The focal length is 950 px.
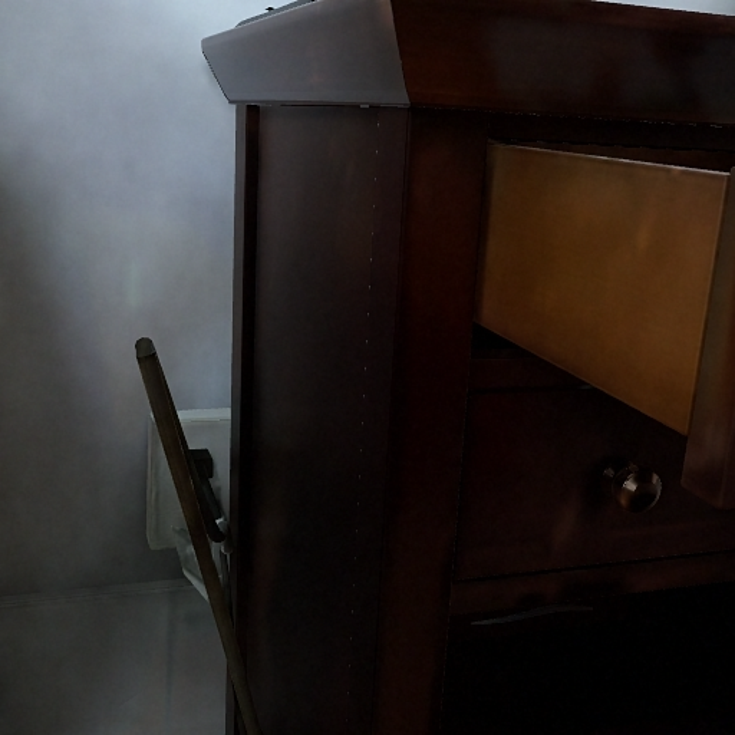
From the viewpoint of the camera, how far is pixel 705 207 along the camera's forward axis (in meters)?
0.297

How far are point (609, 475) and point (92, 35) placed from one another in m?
0.545

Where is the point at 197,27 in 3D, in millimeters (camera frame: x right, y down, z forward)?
(-141, -282, 792)

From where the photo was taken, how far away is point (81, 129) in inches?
30.81

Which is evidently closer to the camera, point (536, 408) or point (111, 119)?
point (536, 408)

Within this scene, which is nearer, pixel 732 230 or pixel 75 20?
pixel 732 230

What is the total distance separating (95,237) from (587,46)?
51.3cm

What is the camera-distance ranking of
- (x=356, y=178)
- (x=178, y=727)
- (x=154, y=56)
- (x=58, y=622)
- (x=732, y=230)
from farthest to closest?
(x=178, y=727)
(x=58, y=622)
(x=154, y=56)
(x=356, y=178)
(x=732, y=230)

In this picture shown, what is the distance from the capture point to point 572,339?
1.226ft

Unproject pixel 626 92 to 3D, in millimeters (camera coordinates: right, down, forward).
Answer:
(118, -125, 434)

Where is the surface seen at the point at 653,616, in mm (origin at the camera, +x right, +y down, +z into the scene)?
(294, 256, 978)

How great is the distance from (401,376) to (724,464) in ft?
0.603

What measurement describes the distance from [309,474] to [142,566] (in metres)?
0.343

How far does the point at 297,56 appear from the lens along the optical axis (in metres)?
0.526

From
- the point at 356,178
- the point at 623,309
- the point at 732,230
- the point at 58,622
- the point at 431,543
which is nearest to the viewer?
the point at 732,230

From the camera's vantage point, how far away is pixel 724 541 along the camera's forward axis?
547 millimetres

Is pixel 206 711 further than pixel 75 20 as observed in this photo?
Yes

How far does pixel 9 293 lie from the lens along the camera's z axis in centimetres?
79.7

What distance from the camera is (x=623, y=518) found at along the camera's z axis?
51.9 centimetres

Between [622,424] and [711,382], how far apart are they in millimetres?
207

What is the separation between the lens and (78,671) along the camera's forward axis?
89.1cm

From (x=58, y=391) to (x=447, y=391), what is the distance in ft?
1.582

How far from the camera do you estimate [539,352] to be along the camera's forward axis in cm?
39.9
